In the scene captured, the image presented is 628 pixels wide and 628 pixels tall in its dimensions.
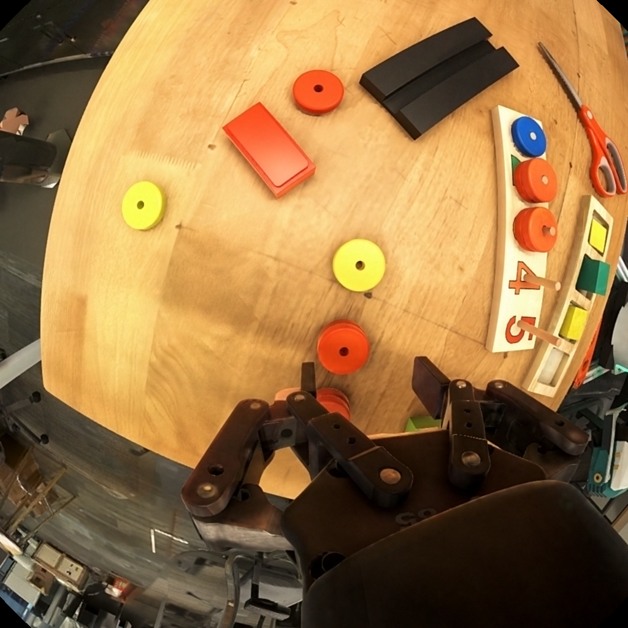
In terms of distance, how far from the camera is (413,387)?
0.16m

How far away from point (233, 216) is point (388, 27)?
0.21 meters

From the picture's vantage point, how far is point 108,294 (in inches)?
8.12

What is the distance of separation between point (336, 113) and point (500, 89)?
0.533 ft

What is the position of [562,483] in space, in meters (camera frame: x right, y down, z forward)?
(0.048, 0.033, 0.035)

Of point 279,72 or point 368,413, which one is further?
point 368,413

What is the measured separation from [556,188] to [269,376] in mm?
285

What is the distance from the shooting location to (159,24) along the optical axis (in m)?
0.14

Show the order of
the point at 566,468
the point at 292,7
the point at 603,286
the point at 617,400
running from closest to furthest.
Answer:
1. the point at 566,468
2. the point at 292,7
3. the point at 603,286
4. the point at 617,400

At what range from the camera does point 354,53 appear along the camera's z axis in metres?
0.16

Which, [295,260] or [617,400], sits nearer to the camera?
[295,260]

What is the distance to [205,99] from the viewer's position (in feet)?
0.56

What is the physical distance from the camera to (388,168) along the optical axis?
0.625 ft

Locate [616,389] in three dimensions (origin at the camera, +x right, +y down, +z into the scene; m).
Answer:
(0.740, 0.184, 0.416)

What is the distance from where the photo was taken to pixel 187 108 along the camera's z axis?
0.563 ft

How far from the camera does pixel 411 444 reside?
0.09 meters

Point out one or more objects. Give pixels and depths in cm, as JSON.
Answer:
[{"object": "orange disc", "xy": [544, 242], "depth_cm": 17.3}, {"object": "wooden peg holder", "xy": [509, 327], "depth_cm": 21.2}, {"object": "yellow token", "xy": [349, 257], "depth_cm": 19.6}, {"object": "black grooved slab", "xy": [438, 82], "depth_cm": 16.6}, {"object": "red token", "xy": [331, 100], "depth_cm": 16.7}, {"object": "yellow disc", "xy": [139, 216], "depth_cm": 18.2}]

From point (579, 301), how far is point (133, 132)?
439 millimetres
